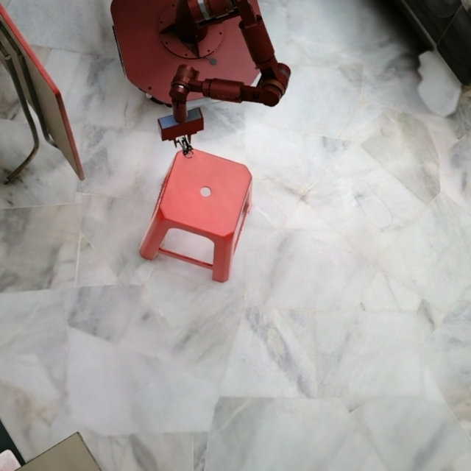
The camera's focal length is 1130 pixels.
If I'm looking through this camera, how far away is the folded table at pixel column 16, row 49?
3.35 metres
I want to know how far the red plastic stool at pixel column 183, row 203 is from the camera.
3.89 metres
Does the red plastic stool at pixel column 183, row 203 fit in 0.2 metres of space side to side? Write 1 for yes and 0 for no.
0
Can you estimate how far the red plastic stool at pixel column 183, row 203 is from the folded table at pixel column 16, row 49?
0.84 metres
